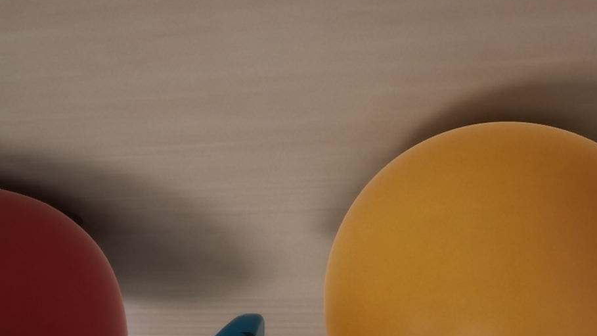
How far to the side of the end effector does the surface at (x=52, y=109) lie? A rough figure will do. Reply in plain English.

The left/right gap between the gripper fingers and the surface at (x=52, y=109) measures 5 cm to the left.

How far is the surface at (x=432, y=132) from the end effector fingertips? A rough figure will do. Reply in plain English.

Measured from the fingertips, the surface at (x=432, y=132) is 4 cm away.

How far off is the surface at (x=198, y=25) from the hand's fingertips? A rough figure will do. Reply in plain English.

Straight-line range from the fingertips to the surface at (x=198, y=25): 6 cm.

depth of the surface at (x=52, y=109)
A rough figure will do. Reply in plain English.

The photo places the surface at (x=52, y=109) at a depth of 11 cm.

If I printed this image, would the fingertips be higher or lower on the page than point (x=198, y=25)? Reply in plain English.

In the image, the fingertips appear lower than point (x=198, y=25).

